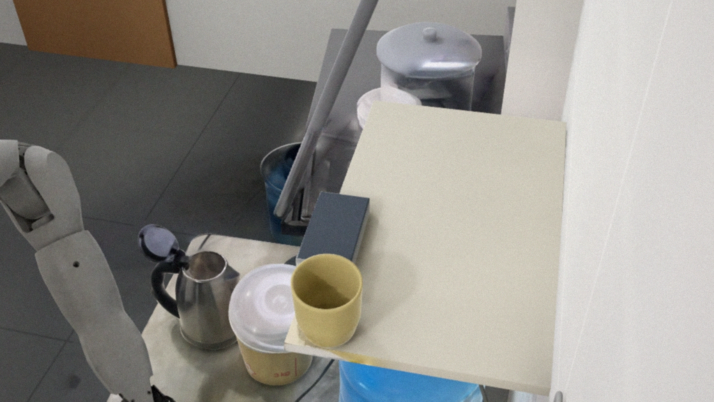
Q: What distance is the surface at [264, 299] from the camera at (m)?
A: 1.63
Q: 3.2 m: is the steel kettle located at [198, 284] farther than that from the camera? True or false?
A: false
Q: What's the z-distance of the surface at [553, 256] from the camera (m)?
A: 1.03
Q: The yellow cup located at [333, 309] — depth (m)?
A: 0.86
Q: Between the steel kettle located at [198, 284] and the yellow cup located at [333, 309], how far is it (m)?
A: 0.88
